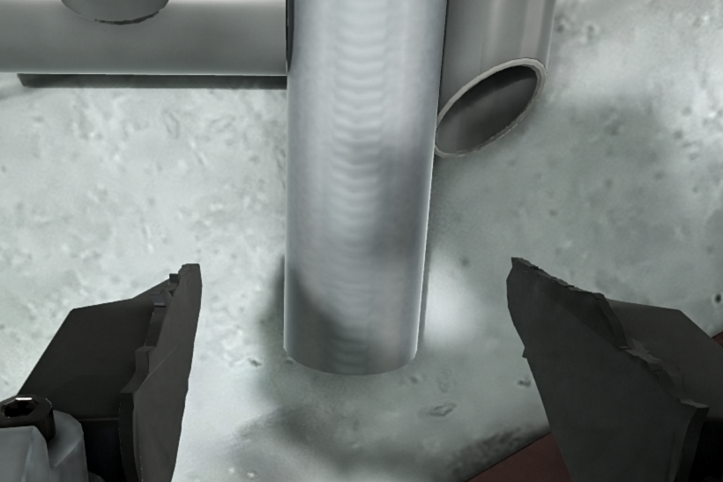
**Question:** Which way should the end effector shift to line up with pixel (397, 234), left or right?
**Answer:** I'm going with right.

**Question:** Would a move to the left bring the gripper in line with pixel (154, 26)? (yes/no)
**Answer:** Yes.

**Question:** Is the wide grey pipe at (347, 134) less than 3 in from the gripper's fingertips? (yes/no)
**Answer:** Yes.

**Question:** Would a 2 in advance of the TCP along its approach vector fall short of pixel (397, 234)? (yes/no)
**Answer:** No.

